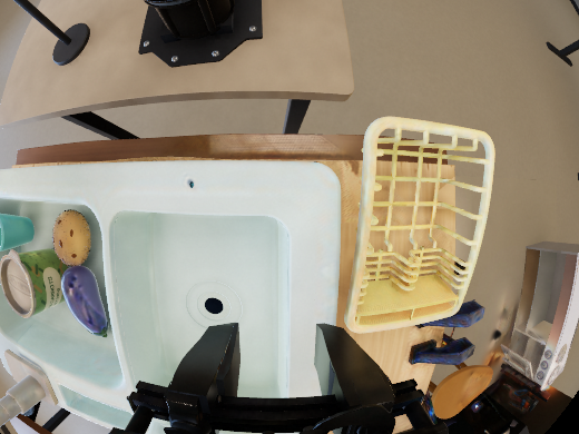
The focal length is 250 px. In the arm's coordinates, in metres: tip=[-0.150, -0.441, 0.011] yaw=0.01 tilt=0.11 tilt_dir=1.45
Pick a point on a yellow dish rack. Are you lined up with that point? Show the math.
Yellow dish rack: pixel (363, 306)
Spot straight below the gripper: (274, 283)
Error right in the picture ~ 0.077 m
Error up in the picture ~ -0.024 m
Picture right, in the arm's axes = (cos(yaw), sin(yaw)) = (cos(0.01), sin(0.01)) = (1.000, 0.010)
Picture up, in the arm's axes = (-sin(yaw), cos(yaw)) = (-0.010, 1.000)
Move = error right * picture right + error up * picture up = 0.077 * (1.000, 0.010) + (-0.024) * (-0.010, 1.000) = (0.077, -0.023) m
New position = tip + move = (-0.150, -0.441) + (0.077, -0.023) = (-0.073, -0.464) m
Length of the move = sqrt(0.077**2 + (-0.023)**2) = 0.080 m
Lined up (within 0.02 m)? 0.080 >= 0.02, so no
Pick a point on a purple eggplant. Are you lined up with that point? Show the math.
Purple eggplant: pixel (82, 283)
Spot straight below the gripper: (274, 283)
Error right in the picture ~ -0.168 m
Error up in the picture ~ -0.008 m
Picture right, in the arm's axes = (cos(yaw), sin(yaw)) = (cos(0.01), sin(0.01)) = (1.000, 0.010)
Picture up, in the arm's axes = (-sin(yaw), cos(yaw)) = (-0.010, 1.000)
Move = error right * picture right + error up * picture up = -0.168 * (1.000, 0.010) + (-0.008) * (-0.010, 1.000) = (-0.168, -0.010) m
New position = tip + move = (-0.150, -0.441) + (-0.168, -0.010) = (-0.318, -0.451) m
Length of the move = sqrt((-0.168)**2 + (-0.010)**2) = 0.168 m
Lined up (within 0.02 m)? 0.168 >= 0.02, so no
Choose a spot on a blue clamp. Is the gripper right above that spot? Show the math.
Blue clamp: pixel (460, 354)
Spot straight below the gripper: (274, 283)
Error right in the picture ~ 0.205 m
Error up in the picture ~ -0.106 m
Picture right, in the arm's axes = (cos(yaw), sin(yaw)) = (cos(0.01), sin(0.01)) = (1.000, 0.010)
Picture up, in the arm's axes = (-sin(yaw), cos(yaw)) = (-0.010, 1.000)
Move = error right * picture right + error up * picture up = 0.205 * (1.000, 0.010) + (-0.106) * (-0.010, 1.000) = (0.206, -0.104) m
New position = tip + move = (-0.150, -0.441) + (0.206, -0.104) = (0.056, -0.545) m
Length of the move = sqrt(0.206**2 + (-0.104)**2) = 0.231 m
Lined up (within 0.02 m)? 0.231 >= 0.02, so no
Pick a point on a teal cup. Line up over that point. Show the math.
Teal cup: pixel (21, 230)
Spot straight below the gripper: (274, 283)
Error right in the picture ~ -0.275 m
Error up in the picture ~ 0.028 m
Picture right, in the arm's axes = (cos(yaw), sin(yaw)) = (cos(0.01), sin(0.01)) = (1.000, 0.010)
Picture up, in the arm's axes = (-sin(yaw), cos(yaw)) = (-0.010, 1.000)
Move = error right * picture right + error up * picture up = -0.275 * (1.000, 0.010) + 0.028 * (-0.010, 1.000) = (-0.275, 0.025) m
New position = tip + move = (-0.150, -0.441) + (-0.275, 0.025) = (-0.425, -0.416) m
Length of the move = sqrt((-0.275)**2 + 0.025**2) = 0.276 m
Lined up to begin with (within 0.02 m)? 0.276 >= 0.02, so no
